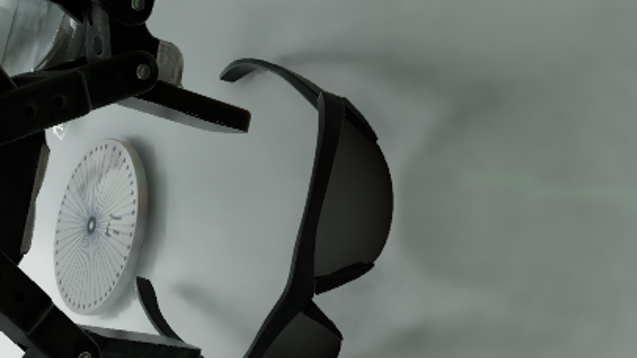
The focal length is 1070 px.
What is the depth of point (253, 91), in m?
0.513
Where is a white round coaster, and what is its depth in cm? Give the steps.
Location: (83, 263)
Endpoints: (83, 315), (118, 139)
Apparent span = √((118 − 83)² + (315 − 139)²) = 179 px
Real span ≈ 10.2 cm
Distance from the camera = focal length × real span ÷ apparent span = 1070 × 10.2 ÷ 179 = 61.0 cm
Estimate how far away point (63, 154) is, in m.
0.690
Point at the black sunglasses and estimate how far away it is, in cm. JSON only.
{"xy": [342, 192], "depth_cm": 39.8}
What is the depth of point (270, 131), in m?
0.496
